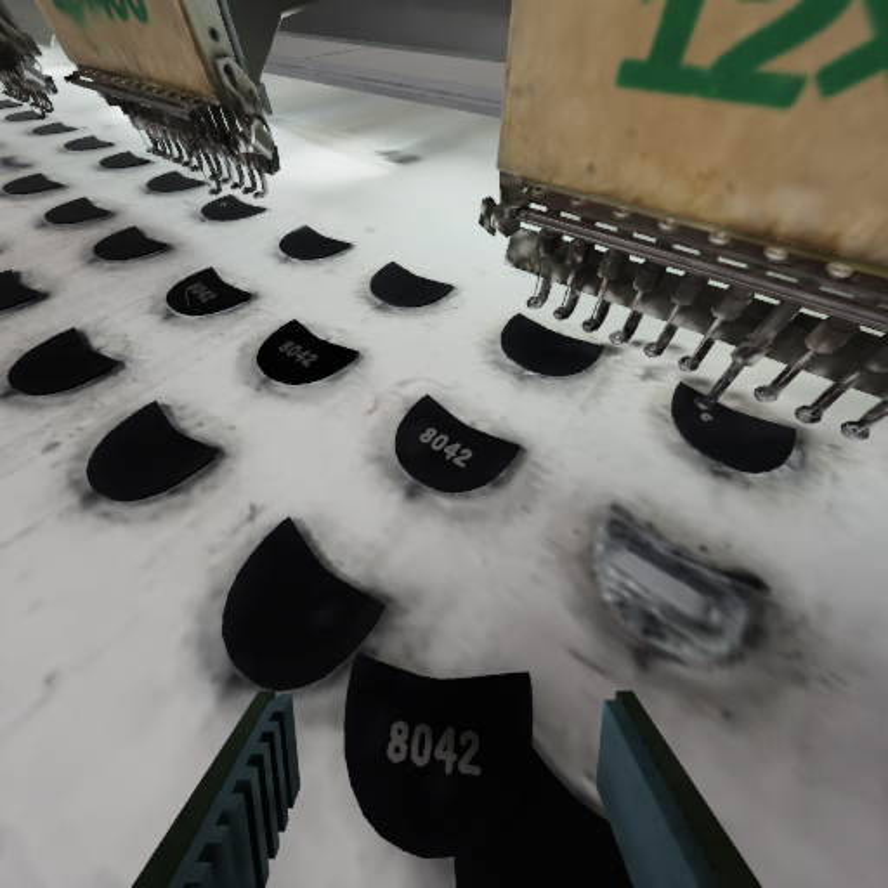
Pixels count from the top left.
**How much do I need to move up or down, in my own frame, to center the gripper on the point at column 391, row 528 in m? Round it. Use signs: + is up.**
+0.02

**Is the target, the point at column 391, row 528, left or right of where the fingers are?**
left

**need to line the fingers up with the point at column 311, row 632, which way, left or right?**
left

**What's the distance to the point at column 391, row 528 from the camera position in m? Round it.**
0.14

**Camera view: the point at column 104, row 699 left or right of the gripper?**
left

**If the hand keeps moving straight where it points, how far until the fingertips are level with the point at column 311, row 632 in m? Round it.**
0.04

